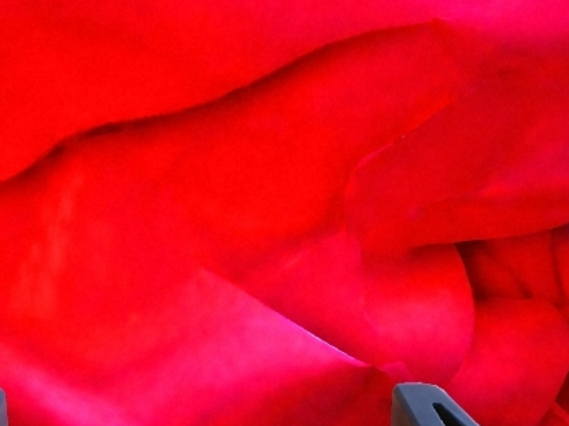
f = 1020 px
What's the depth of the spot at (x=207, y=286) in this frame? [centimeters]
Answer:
12.9
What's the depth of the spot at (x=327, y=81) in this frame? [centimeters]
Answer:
13.3
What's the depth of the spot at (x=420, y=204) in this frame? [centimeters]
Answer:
14.1
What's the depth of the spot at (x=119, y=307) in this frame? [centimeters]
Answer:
13.0
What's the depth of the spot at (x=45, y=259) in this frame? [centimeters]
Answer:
13.4
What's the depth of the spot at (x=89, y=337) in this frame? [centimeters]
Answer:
12.9
